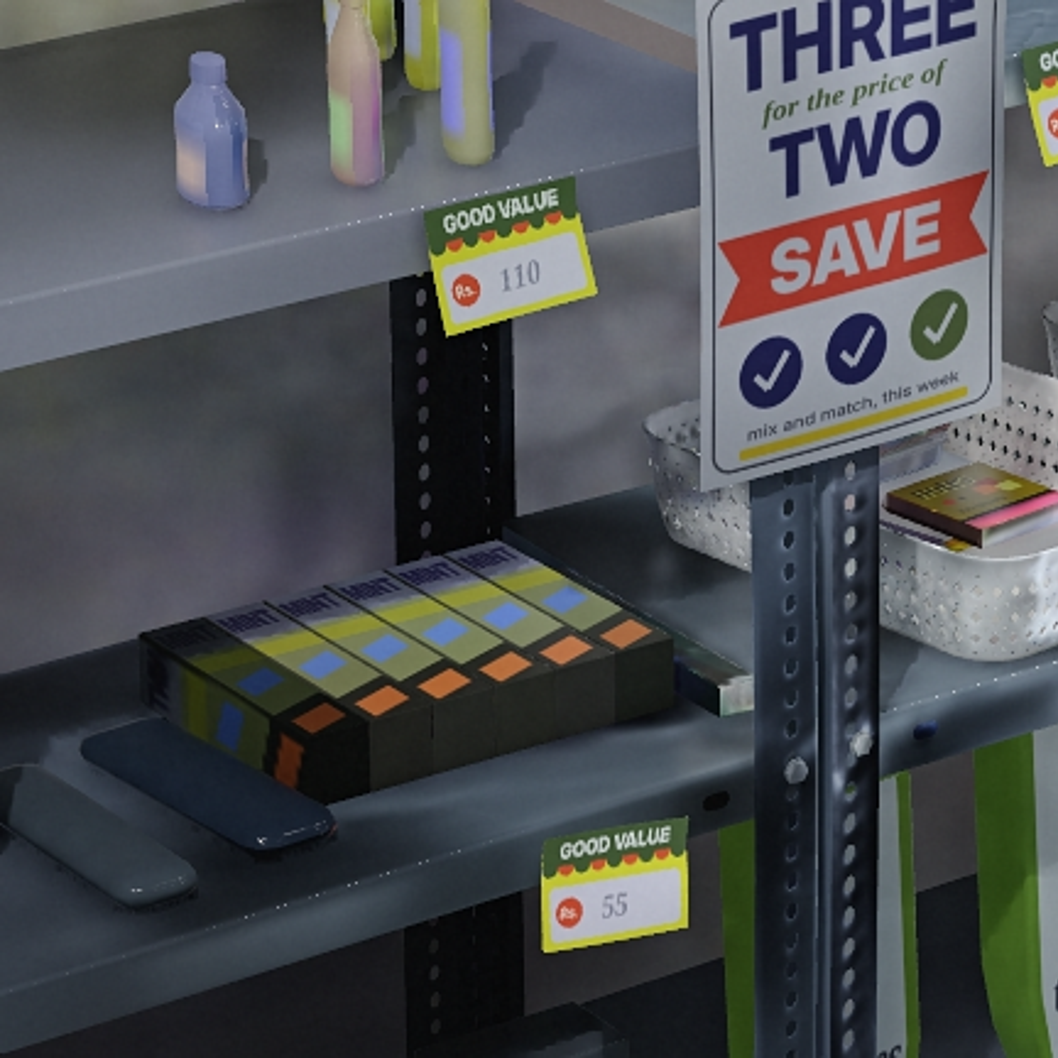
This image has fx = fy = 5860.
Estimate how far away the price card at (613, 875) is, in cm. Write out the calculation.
Actual span ≈ 6.6 cm
Endpoints: (606, 827), (624, 937)
Span in pixels = √((624 − 606)² + (937 − 827)²) = 111 px
Distance = focal length × actual span / span in pixels = 5860 × 6.6 / 111 = 348.4 cm
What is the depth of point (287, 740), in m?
3.30
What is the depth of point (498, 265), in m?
3.13
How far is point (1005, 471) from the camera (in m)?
3.74
